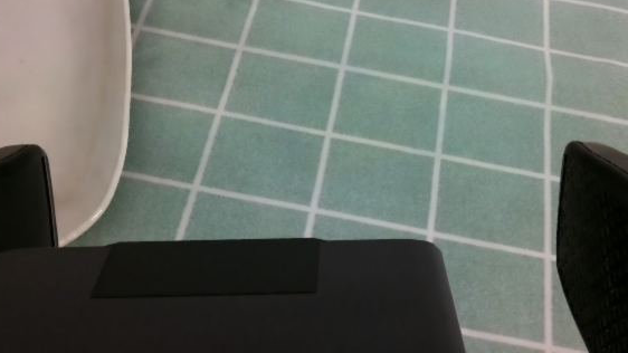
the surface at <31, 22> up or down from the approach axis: Down.
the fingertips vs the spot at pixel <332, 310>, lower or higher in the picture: Higher.
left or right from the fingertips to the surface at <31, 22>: Left.
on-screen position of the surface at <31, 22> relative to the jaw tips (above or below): Above.
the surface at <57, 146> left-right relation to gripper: Left.
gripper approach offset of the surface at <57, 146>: 0.168 meters.
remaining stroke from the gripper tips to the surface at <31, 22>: 0.224 meters.
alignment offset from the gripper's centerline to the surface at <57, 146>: Left: 0.104 meters and down: 0.061 meters.
